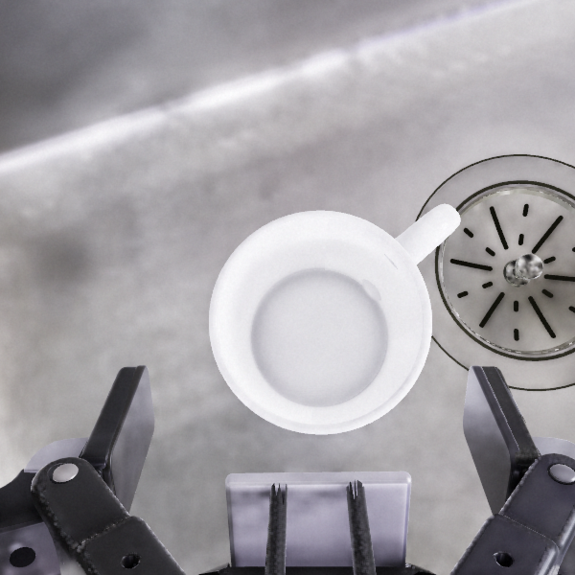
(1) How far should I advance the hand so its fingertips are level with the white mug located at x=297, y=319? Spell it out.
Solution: nine centimetres
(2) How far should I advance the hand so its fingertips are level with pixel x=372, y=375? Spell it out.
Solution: seven centimetres
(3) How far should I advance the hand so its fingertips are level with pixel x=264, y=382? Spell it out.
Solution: six centimetres
